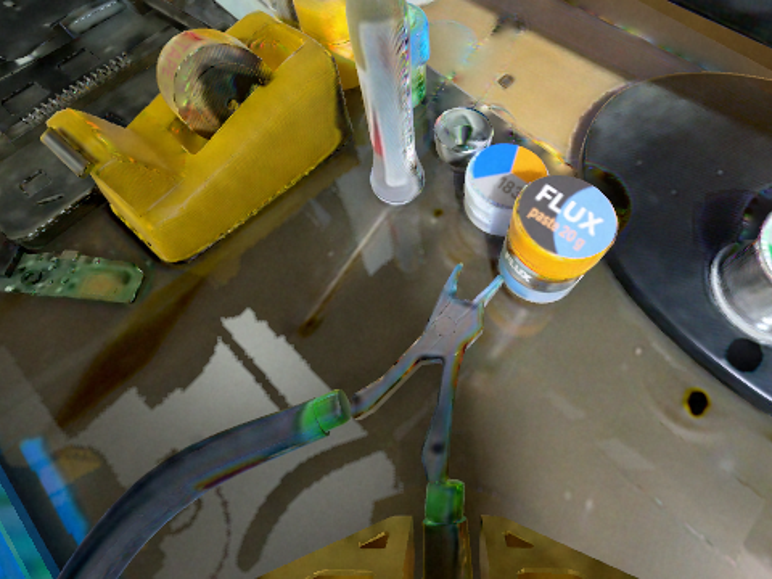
What planar nudge makes the fingers point straight at the yellow tape dispenser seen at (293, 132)? Use cm. No need to be exact. Don't use digits.
Answer: Seven centimetres to the left, nine centimetres up
find the forward offset of the yellow tape dispenser from the fingertips along the gripper's axis
Use cm. No need to be exact. Don't use digits.
Answer: Eleven centimetres
Please say if the tape roll is on the left or right of the tool.
Answer: Left
Alignment to the white glue tube, two components please: lateral and vertical. Use cm. No need to be exact. Don't use digits.
Answer: Two centimetres to the left, eleven centimetres up
How far should the end effector advance along its axis to be level with the round silver metal cup? Use cm. No need to be exact. Don't use digits.
Answer: Twelve centimetres
Measure how far the round silver metal cup sits above or below the gripper's centerline in the wrist view. Use cm. No need to be exact. Don't use digits.
Answer: Ten centimetres up
How far to go forward till I'm level with the white glue tube? Use cm. No need to be exact. Don't use digits.
Answer: Six centimetres
How far is the tape roll beyond where the jaws currently end, along the gripper axis? Use cm. No need to be exact. Don't use digits.
Answer: Ten centimetres
